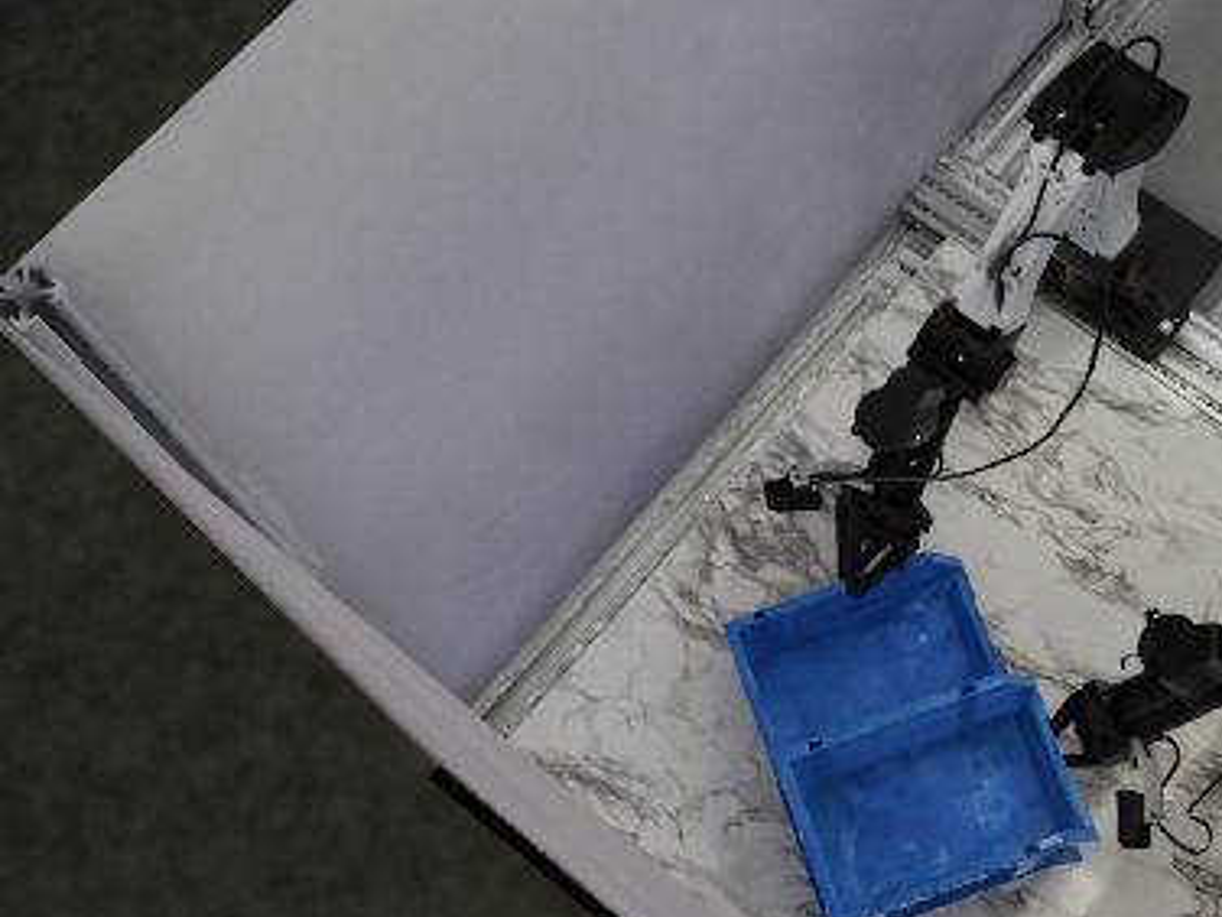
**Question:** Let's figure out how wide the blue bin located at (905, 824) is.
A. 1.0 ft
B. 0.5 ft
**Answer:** B

